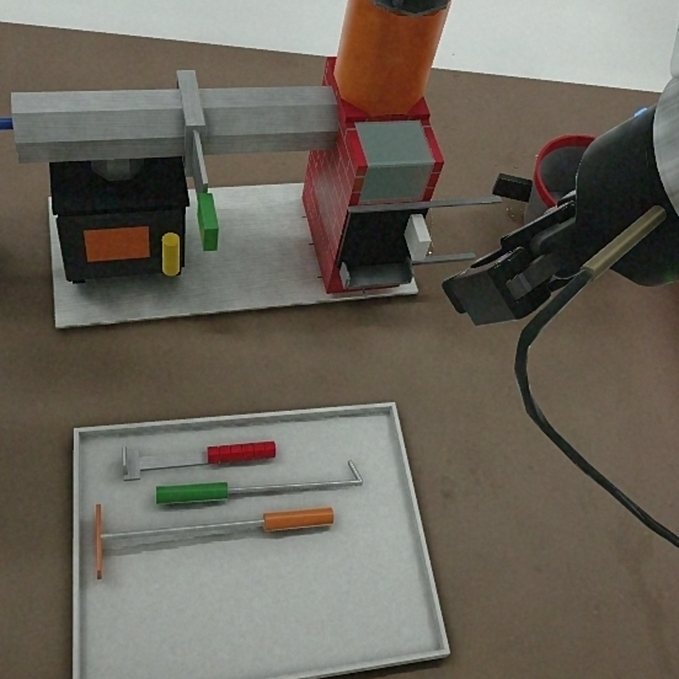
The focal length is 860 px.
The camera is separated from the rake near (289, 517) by 746mm.
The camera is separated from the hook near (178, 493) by 743mm.
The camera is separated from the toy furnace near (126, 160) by 766mm.
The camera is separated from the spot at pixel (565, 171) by 1007mm.
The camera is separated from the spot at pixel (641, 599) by 775mm.
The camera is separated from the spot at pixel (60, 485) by 753mm.
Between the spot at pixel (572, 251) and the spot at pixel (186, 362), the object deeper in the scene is the spot at pixel (186, 362).
